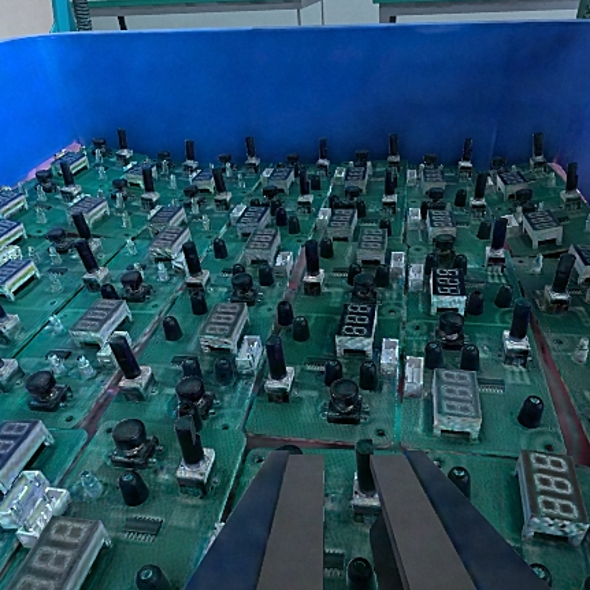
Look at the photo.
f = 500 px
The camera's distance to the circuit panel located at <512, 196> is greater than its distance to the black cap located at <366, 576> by 0.207 m.
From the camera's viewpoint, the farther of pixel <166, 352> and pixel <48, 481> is pixel <166, 352>.
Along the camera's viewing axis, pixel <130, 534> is 0.135 m out.
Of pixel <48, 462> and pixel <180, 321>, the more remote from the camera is pixel <180, 321>.
